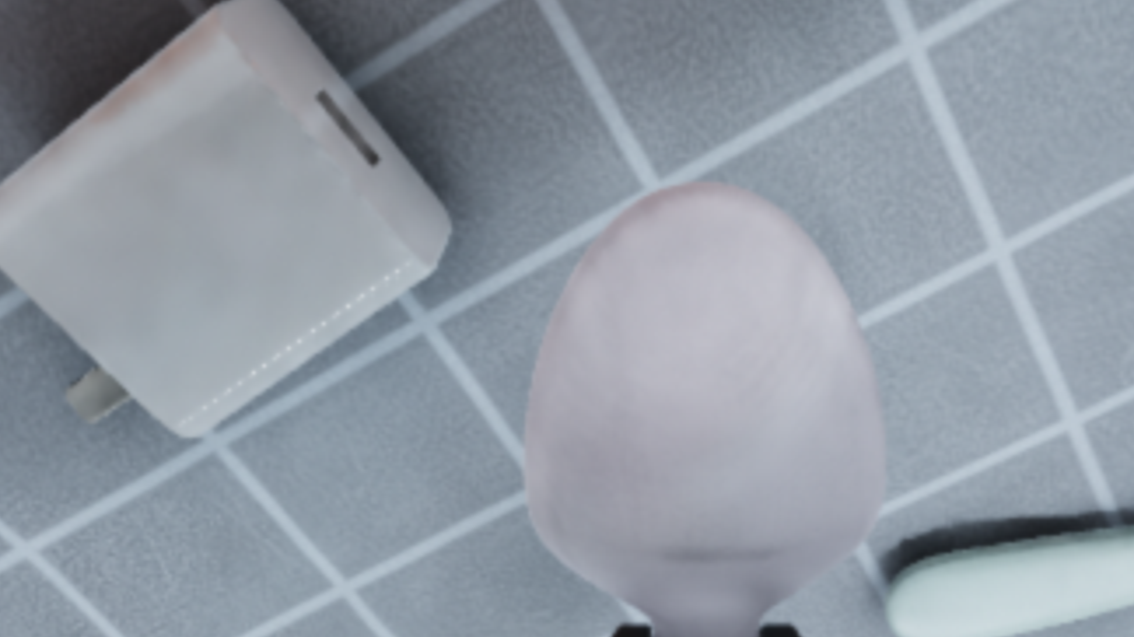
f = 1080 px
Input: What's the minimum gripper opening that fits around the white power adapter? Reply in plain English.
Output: The breadth of the white power adapter is about 56 mm.
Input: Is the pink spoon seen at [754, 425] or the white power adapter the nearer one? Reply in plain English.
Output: Of the pink spoon seen at [754, 425] and the white power adapter, nearest the camera position is the pink spoon.
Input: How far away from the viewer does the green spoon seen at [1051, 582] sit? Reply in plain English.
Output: Judging by eye, the green spoon seen at [1051, 582] is 218 mm from the camera.
